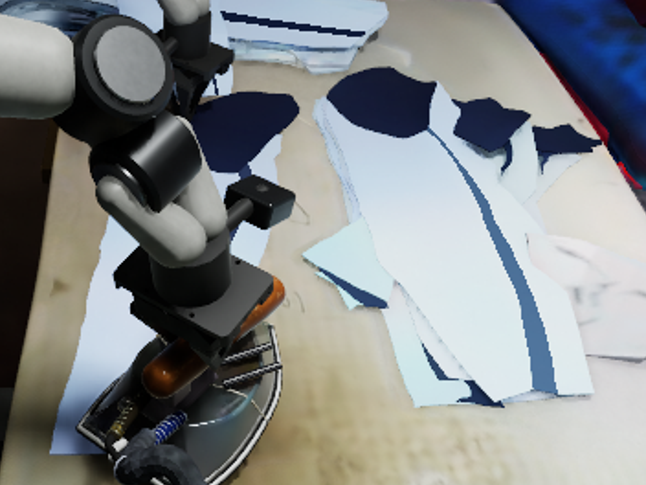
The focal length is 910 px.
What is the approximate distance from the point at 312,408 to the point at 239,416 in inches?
4.75

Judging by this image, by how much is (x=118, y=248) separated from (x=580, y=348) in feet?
1.606

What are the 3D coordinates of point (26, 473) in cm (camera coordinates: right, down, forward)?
(-24.8, 19.3, 73.2)

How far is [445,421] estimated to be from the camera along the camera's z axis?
843mm

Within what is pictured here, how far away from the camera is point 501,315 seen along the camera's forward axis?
0.955 m

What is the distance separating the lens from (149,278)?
64.5 centimetres

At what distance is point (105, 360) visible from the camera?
2.746 feet

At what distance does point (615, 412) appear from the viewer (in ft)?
2.897

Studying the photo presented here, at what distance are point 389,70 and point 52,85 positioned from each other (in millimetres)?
872

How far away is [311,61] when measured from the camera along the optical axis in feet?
4.284

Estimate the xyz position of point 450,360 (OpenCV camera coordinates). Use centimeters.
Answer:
(12.5, 11.7, 90.0)

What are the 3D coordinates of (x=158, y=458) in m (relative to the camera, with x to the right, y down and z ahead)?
(-0.103, 0.136, 0.557)

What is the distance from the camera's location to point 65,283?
91.3cm

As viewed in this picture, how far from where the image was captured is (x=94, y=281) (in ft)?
3.009

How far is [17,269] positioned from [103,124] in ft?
5.262

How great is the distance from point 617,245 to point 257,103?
486mm

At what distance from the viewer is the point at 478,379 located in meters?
0.879
